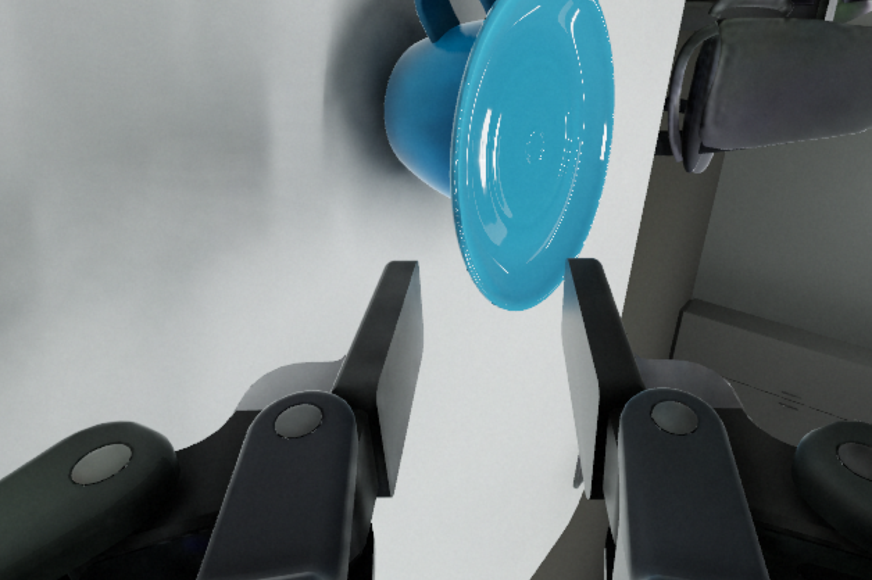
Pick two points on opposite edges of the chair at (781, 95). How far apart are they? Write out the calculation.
True size ≈ 33.1 cm
Endpoints: (781, 18), (781, 143)
Size in the image = 143 − 18 = 125 px
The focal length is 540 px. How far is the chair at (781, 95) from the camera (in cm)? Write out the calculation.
Distance = focal length × true size ÷ size in the image = 540 × 33.1 ÷ 125 = 143.0 cm
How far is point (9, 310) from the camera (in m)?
0.097
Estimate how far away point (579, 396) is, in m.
0.086
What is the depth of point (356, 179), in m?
0.162
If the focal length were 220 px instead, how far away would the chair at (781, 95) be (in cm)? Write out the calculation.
Distance = focal length × true size ÷ size in the image = 220 × 33.1 ÷ 125 = 58.3 cm
